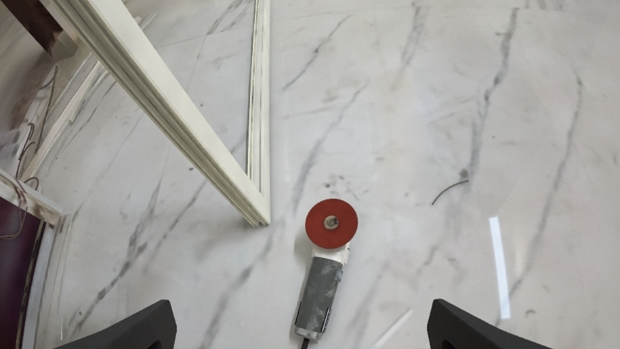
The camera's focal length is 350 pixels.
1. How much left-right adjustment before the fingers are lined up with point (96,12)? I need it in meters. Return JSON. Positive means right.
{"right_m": -0.199}
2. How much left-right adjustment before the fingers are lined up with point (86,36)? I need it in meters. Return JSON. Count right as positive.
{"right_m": -0.223}
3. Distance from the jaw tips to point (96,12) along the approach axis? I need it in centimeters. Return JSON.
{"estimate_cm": 22.4}
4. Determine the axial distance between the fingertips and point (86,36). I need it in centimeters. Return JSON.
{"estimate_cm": 24.0}
